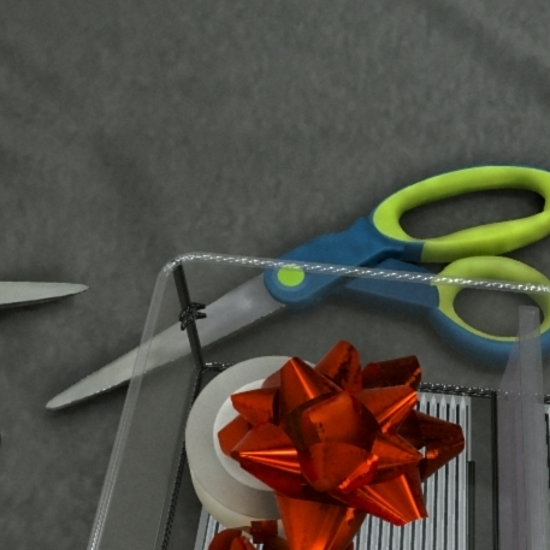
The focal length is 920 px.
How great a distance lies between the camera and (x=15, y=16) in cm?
43.5

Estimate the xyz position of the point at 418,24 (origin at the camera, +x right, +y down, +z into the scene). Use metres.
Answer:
(0.067, -0.117, 0.428)

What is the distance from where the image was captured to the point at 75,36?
0.424 m

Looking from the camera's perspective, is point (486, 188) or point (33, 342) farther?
point (486, 188)

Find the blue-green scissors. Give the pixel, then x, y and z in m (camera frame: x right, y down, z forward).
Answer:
(372,246), at (0.036, -0.011, 0.335)

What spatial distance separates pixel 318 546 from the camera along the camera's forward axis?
234 mm

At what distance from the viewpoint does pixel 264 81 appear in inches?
15.99

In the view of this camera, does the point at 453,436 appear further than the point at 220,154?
No

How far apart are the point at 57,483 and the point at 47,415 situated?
2.5cm

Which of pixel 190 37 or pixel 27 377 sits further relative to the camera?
pixel 190 37

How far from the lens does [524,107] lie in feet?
1.296

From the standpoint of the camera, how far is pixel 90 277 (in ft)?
1.101

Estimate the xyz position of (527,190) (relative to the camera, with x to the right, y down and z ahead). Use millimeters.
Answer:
(101, -34, 364)

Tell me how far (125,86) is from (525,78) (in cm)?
17.6

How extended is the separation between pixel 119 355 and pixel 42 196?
0.080 meters

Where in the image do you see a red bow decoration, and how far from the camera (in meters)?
(355, 454), 0.234 meters

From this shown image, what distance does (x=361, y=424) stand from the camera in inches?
9.72

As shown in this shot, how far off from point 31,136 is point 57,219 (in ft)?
0.167

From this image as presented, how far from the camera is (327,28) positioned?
426 millimetres
